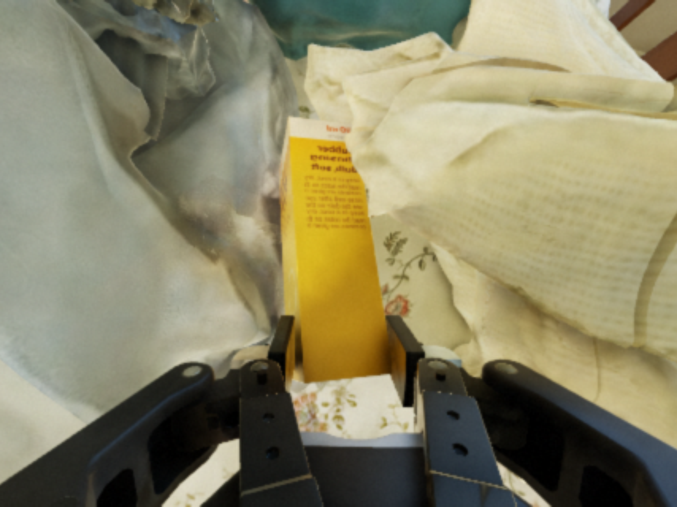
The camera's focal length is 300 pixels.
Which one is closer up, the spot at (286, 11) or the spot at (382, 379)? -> The spot at (286, 11)
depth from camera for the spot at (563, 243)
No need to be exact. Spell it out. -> Ten centimetres
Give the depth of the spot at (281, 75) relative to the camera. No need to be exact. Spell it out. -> Twenty centimetres
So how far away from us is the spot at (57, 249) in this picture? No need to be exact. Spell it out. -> Nine centimetres
